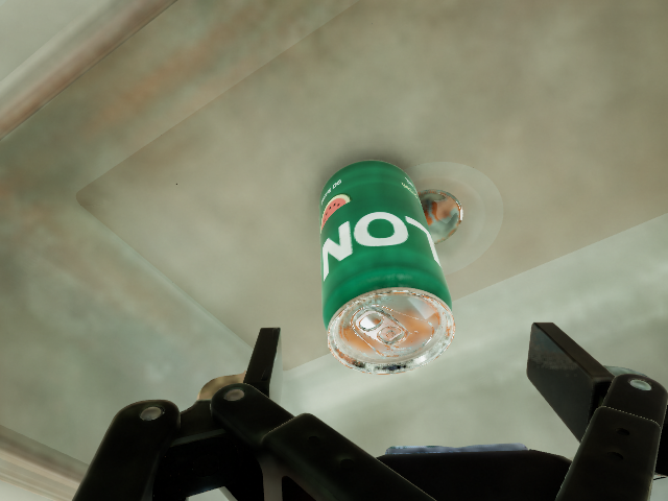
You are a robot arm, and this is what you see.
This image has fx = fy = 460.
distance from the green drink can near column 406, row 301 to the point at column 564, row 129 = 145 millimeters
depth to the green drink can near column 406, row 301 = 183 millimeters
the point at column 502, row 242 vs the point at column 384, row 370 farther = the point at column 502, row 242
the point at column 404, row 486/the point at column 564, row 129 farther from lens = the point at column 564, row 129
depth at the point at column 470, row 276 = 319 millimeters
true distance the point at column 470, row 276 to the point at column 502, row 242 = 33 millimeters
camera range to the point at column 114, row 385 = 287 millimeters
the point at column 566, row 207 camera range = 284 millimeters
